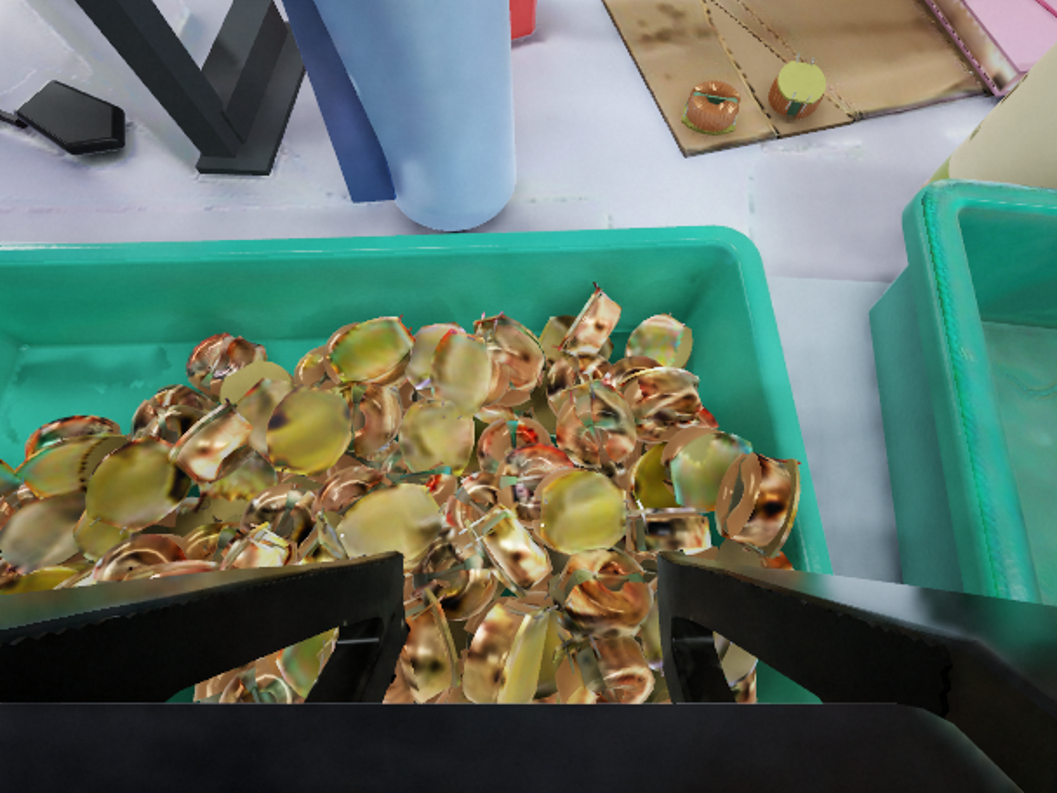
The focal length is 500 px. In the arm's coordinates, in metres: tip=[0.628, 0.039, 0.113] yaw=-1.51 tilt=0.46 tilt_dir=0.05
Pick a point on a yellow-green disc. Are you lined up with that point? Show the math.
Yellow-green disc: pixel (134, 475)
Spot straight below the gripper: (542, 582)
Error right in the picture: about -0.149 m
Error up in the picture: about 0.036 m
Picture right, in the arm's axes = (cos(yaw), sin(yaw)) = (cos(-1.51), sin(-1.51)) = (0.061, -0.998)
Picture up, in the arm's axes = (-sin(yaw), cos(yaw)) = (0.998, 0.061)
Move = error right * picture right + error up * picture up = -0.149 * (0.061, -0.998) + 0.036 * (0.998, 0.061) = (0.027, 0.151) m
Target = tip + move = (0.628, 0.039) + (0.027, 0.151) = (0.655, 0.190) m
Length of the move = sqrt(0.027^2 + 0.151^2) = 0.153 m
Lined up (within 0.02 m)? 0.153 >= 0.02, so no
